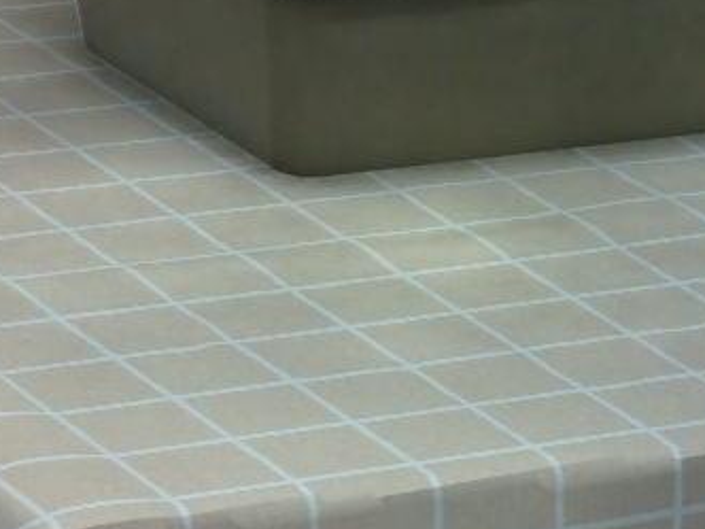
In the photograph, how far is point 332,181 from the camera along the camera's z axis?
8.140 ft

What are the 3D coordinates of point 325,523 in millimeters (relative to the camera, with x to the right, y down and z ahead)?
(-9, 86, 2187)

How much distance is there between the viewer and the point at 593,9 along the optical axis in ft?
8.212

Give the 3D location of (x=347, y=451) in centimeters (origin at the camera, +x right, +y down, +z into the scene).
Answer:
(-0.2, 6.3, 222.2)

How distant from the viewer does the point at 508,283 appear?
2.393 meters

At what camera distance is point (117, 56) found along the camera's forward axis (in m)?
2.571

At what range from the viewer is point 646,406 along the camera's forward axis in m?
2.288

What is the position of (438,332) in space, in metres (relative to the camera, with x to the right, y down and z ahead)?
(0.031, 0.024, 2.339)

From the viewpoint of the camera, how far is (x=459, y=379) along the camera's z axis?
2.296 m

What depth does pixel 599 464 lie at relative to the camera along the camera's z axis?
2239 mm

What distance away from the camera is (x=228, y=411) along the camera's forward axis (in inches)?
88.45

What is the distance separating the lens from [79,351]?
2287mm
